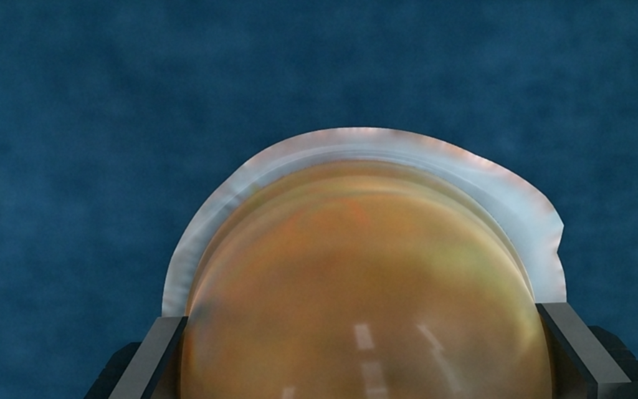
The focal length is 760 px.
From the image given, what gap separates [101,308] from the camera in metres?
0.229

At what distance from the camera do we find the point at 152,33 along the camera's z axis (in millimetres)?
210

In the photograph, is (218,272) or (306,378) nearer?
(306,378)

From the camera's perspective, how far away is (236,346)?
122mm

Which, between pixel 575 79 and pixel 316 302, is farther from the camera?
pixel 575 79

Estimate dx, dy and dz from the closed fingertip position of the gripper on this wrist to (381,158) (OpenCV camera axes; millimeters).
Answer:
(5, -40, 8)

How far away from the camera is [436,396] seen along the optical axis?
11.3 cm

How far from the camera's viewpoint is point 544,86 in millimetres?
212

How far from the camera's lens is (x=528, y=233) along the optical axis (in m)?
0.165

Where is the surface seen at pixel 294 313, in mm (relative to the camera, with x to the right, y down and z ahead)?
(-4, 18, 118)

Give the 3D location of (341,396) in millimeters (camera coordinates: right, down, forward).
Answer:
(3, 29, 112)

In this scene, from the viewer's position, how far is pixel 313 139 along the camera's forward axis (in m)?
0.159

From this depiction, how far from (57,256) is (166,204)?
0.120 feet

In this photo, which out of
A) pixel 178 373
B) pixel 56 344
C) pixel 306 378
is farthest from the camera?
pixel 56 344

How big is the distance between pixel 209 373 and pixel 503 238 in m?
0.068

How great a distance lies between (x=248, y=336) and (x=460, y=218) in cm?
4.8

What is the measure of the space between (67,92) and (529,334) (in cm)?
14.6

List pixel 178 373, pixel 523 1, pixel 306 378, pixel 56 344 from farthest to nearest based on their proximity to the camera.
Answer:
pixel 56 344, pixel 523 1, pixel 178 373, pixel 306 378

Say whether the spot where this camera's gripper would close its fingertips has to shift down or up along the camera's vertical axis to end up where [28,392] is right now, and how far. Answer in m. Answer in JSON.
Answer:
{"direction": "down", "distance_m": 0.028}

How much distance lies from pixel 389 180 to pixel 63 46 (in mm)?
110

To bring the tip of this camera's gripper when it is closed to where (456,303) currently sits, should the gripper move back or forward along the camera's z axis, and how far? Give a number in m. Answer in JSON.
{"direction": "back", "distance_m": 0.034}

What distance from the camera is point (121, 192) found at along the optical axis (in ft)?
0.723

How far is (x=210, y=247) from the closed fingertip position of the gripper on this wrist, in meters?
0.038

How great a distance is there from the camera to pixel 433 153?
0.160 meters

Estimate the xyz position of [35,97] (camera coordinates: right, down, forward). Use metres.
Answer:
(-0.080, -0.029, 0.215)

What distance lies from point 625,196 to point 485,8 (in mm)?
67

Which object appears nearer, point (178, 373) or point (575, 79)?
point (178, 373)
